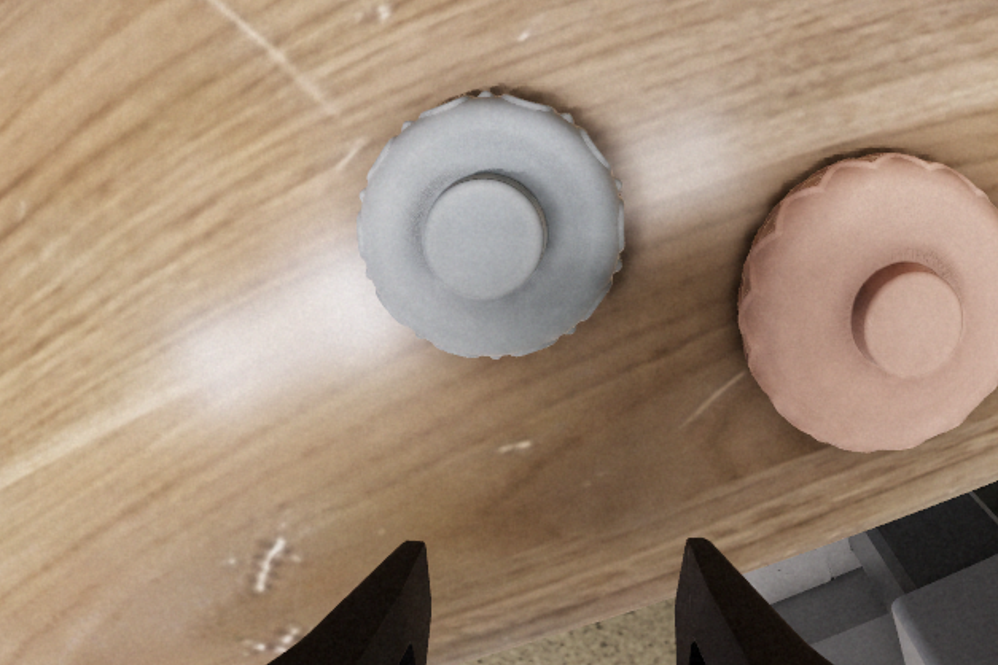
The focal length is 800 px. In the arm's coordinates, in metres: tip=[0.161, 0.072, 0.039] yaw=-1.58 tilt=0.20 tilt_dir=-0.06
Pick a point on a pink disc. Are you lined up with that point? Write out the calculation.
Pink disc: pixel (863, 252)
Where the gripper would land: (559, 368)
Gap right in the picture: about 0.068 m
Gap up in the picture: about 0.039 m
Picture right, in the arm's axes = (cos(yaw), sin(yaw)) = (cos(-1.58), sin(-1.58)) = (-0.009, -1.000)
Picture up, in the arm's axes = (-sin(yaw), cos(yaw)) = (1.000, -0.009)
Move = gap right * picture right + gap up * picture up = 0.068 * (-0.009, -1.000) + 0.039 * (1.000, -0.009) = (0.038, -0.068) m
Goal = tip + move = (0.161, 0.072) + (0.038, -0.068) = (0.199, 0.004) m
Distance to move = sqrt(0.038^2 + (-0.068)^2) = 0.078 m
Lined up (within 0.02 m)? 0.078 >= 0.02, so no
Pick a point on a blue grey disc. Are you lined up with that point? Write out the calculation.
Blue grey disc: pixel (470, 269)
Where the gripper would land: (559, 368)
Gap right in the picture: about -0.020 m
Gap up in the picture: about 0.030 m
Picture right, in the arm's axes = (cos(yaw), sin(yaw)) = (cos(-1.58), sin(-1.58)) = (-0.009, -1.000)
Picture up, in the arm's axes = (-sin(yaw), cos(yaw)) = (1.000, -0.009)
Move = gap right * picture right + gap up * picture up = -0.020 * (-0.009, -1.000) + 0.030 * (1.000, -0.009) = (0.030, 0.020) m
Goal = tip + move = (0.161, 0.072) + (0.030, 0.020) = (0.191, 0.092) m
Distance to move = sqrt(0.030^2 + 0.020^2) = 0.036 m
Lined up (within 0.02 m)? 0.036 >= 0.02, so no
